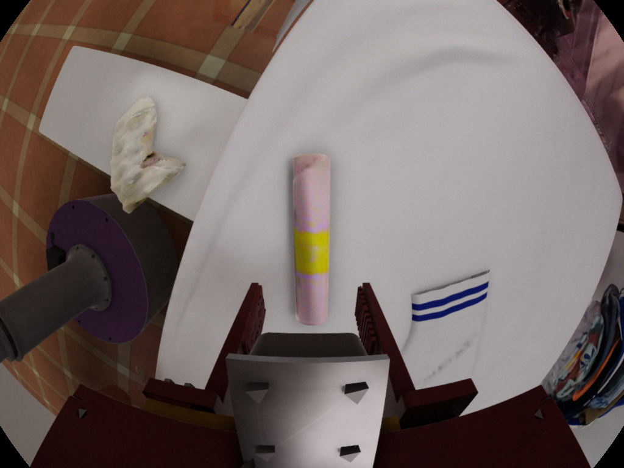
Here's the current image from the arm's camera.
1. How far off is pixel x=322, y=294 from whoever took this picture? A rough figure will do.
22 cm
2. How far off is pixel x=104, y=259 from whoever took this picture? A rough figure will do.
63 cm
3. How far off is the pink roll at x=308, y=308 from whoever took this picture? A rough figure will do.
22 cm
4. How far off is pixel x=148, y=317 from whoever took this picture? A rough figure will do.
70 cm
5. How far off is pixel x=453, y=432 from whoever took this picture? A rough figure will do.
5 cm
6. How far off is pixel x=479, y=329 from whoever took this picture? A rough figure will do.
28 cm
